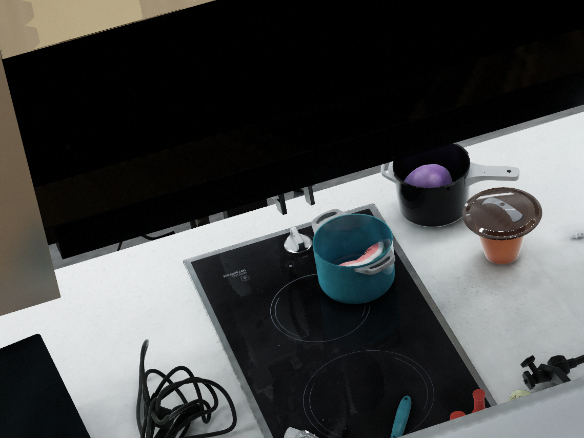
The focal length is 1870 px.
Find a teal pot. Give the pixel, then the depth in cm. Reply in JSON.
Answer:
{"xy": [347, 234], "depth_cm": 268.4}

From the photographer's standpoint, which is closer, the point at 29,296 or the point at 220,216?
the point at 29,296

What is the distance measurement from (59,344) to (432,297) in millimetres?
531

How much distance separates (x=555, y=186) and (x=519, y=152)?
9.9 centimetres

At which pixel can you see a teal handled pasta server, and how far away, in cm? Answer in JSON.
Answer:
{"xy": [405, 403], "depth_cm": 246.5}

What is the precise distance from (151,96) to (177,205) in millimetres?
144

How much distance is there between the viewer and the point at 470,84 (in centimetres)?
202.4

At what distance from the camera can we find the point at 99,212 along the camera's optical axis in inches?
75.88

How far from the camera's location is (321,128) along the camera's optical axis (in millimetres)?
1993

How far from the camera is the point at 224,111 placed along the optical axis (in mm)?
1903

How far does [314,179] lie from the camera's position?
199.6 centimetres

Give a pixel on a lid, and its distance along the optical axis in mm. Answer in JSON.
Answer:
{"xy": [509, 207], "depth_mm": 2628}

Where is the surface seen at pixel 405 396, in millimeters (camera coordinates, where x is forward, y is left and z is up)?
(2477, -150, -235)

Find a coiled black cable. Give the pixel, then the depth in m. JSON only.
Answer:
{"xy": [157, 417], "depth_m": 2.428}

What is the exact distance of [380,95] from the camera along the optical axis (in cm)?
202.3

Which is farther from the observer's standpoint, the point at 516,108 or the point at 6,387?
the point at 6,387

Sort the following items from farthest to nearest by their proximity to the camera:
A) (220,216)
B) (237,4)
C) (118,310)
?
(220,216) > (118,310) > (237,4)

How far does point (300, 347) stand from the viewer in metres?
2.582

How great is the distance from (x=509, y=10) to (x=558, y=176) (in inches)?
35.35

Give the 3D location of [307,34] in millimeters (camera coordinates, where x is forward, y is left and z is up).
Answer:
(1880, -16, 186)

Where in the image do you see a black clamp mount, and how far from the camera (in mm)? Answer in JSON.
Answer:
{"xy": [549, 371], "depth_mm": 2453}

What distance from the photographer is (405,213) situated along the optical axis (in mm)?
2760
